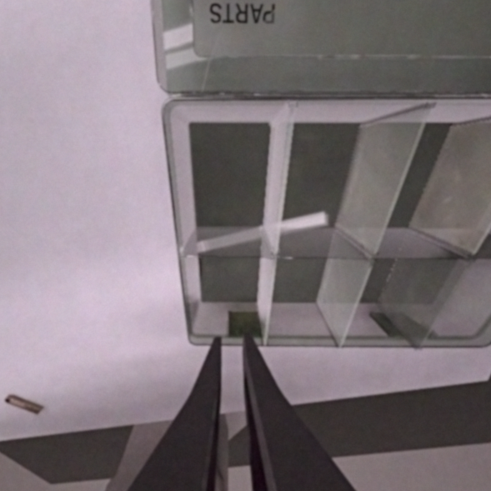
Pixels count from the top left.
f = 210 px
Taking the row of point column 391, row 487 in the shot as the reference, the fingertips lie above it.
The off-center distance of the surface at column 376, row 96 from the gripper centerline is 2.0 inches to the right.
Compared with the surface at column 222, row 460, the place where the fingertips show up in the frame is higher.
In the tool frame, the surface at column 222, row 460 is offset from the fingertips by 0.5 inches to the left, 16.1 inches down and 2.6 inches forward.
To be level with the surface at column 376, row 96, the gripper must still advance 1.2 inches.
